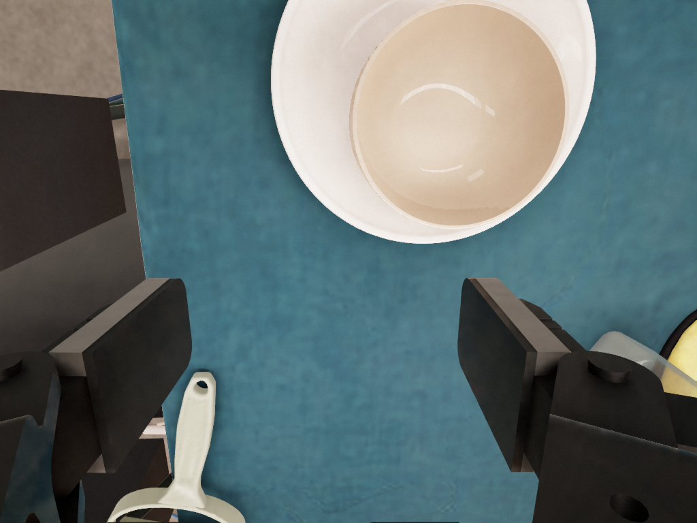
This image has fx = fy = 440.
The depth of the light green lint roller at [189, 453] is 0.376 m.
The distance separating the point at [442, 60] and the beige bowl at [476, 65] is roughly 0.021 m.
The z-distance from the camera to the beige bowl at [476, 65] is 0.274 m.
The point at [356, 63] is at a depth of 0.300 m.
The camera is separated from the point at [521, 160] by 0.272 m.
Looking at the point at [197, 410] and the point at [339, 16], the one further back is the point at [197, 410].
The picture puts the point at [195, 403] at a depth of 0.368 m.
